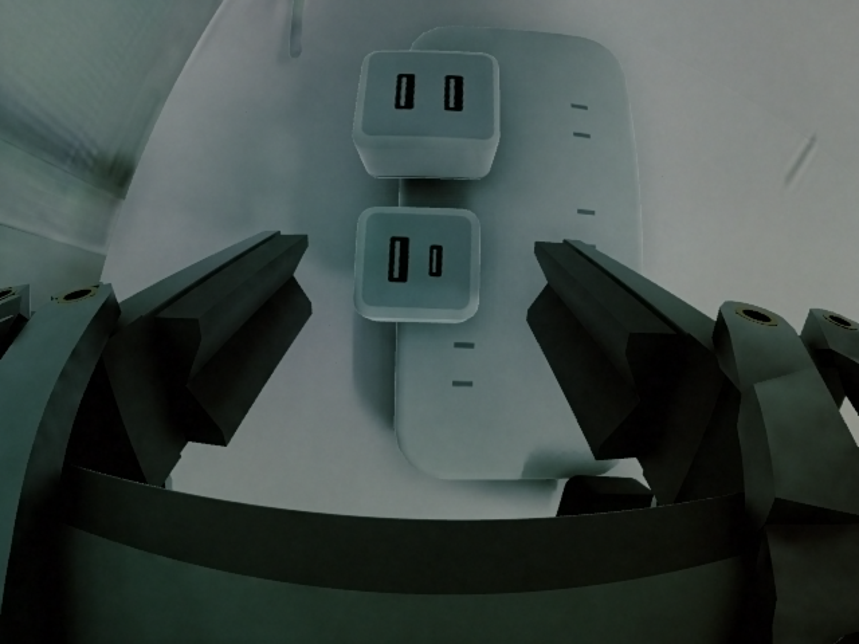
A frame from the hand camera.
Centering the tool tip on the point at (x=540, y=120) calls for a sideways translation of 43 mm to the right.
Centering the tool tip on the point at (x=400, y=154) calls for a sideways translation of 6 mm to the left.
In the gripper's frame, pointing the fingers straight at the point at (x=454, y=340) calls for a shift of 10 mm to the right and 29 mm down.
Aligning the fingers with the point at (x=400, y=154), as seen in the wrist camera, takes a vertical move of 30 mm up.
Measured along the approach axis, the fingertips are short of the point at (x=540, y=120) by 54 mm.
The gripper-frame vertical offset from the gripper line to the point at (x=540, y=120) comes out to 44 mm up.
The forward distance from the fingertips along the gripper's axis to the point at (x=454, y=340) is 21 mm.
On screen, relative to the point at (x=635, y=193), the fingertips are lower.
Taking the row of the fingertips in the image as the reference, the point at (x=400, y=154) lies above it.
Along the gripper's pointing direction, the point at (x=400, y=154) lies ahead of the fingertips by 21 mm.
